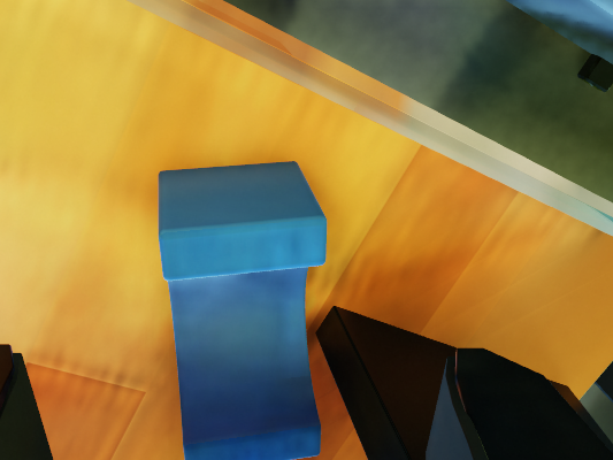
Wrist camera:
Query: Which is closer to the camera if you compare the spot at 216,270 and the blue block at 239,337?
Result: The spot at 216,270
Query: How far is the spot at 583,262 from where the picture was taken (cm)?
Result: Approximately 16.5 centimetres
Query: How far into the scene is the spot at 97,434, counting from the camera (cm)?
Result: Approximately 15.8 centimetres
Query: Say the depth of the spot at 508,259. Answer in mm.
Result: Approximately 159 millimetres
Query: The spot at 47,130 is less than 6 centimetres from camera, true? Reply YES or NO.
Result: NO
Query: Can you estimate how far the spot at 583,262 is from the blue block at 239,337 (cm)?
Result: Approximately 9.4 centimetres
